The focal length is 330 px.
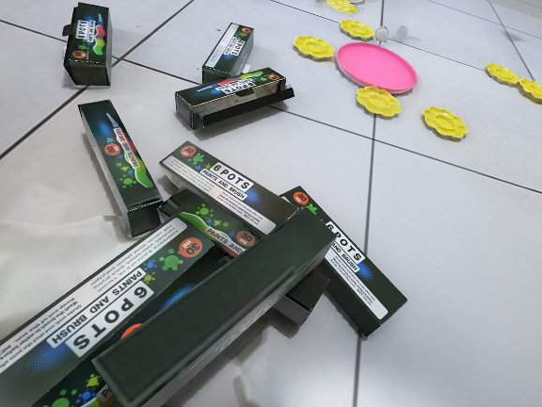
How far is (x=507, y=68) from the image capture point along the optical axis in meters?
0.79

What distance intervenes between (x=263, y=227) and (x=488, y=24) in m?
1.12

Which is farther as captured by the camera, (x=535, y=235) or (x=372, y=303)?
(x=535, y=235)

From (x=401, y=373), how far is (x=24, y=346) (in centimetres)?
28.1

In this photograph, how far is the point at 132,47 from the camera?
53.6 centimetres

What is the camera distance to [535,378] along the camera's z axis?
0.999 feet

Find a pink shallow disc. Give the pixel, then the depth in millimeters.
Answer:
[354,60], 647 millimeters

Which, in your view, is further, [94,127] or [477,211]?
[477,211]

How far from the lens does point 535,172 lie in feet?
1.72

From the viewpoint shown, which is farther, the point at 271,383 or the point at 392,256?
the point at 392,256

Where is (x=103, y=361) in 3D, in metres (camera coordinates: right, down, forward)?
(-0.081, 0.077, 0.166)

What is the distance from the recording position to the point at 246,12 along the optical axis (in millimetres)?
695

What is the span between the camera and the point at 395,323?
12.48 inches

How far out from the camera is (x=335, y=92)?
563 millimetres

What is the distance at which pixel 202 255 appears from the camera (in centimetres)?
24.7

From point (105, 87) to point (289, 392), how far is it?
1.441 feet

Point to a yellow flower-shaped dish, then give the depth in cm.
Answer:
[392,105], 55.9 cm

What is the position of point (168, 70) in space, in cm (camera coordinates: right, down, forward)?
(-15.5, -20.4, 51.5)

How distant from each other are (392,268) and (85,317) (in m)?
0.29

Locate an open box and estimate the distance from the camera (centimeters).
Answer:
(204,98), 42.7 centimeters
